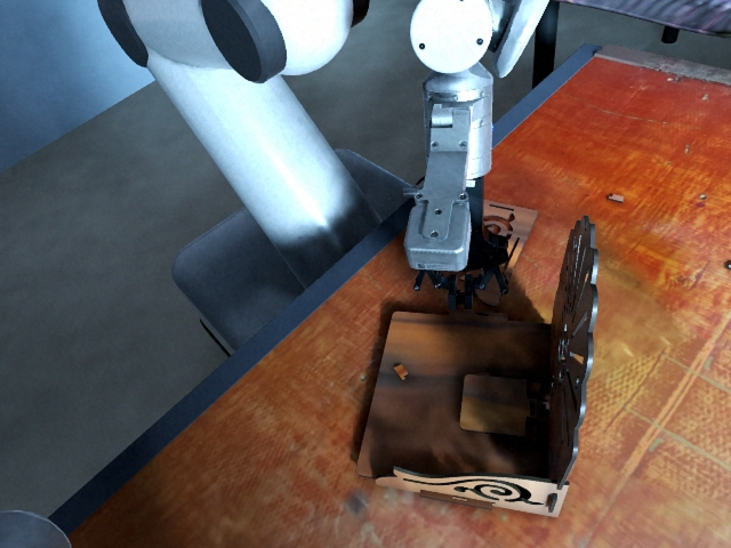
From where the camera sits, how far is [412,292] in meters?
0.63

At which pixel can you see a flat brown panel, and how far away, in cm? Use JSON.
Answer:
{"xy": [501, 394], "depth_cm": 50.3}

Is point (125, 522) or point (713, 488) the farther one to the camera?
point (125, 522)

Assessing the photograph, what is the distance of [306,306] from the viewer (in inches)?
25.30

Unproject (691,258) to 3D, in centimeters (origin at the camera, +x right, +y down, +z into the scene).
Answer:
(35.7, -1.7, 58.7)

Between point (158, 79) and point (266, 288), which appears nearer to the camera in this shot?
point (158, 79)

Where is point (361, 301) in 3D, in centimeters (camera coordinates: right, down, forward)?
(-0.5, 3.3, 63.1)

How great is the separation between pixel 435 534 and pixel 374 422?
0.11 meters

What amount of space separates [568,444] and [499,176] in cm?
44.8

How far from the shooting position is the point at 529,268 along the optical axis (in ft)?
2.03

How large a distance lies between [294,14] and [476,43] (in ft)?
0.71

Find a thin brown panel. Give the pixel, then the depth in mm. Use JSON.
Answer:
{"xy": [536, 392], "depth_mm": 501}

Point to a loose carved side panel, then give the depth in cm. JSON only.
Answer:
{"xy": [522, 232], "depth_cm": 65.0}

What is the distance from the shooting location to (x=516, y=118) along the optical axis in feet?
2.63

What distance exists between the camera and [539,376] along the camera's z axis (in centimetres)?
51.7

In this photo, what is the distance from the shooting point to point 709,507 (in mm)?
433

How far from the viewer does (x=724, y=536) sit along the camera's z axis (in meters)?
0.42

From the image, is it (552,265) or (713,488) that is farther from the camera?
(552,265)

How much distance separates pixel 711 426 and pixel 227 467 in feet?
1.47

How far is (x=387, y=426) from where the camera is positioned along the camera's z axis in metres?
0.52

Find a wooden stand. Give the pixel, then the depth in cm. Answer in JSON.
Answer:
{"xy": [430, 443], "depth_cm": 49.7}
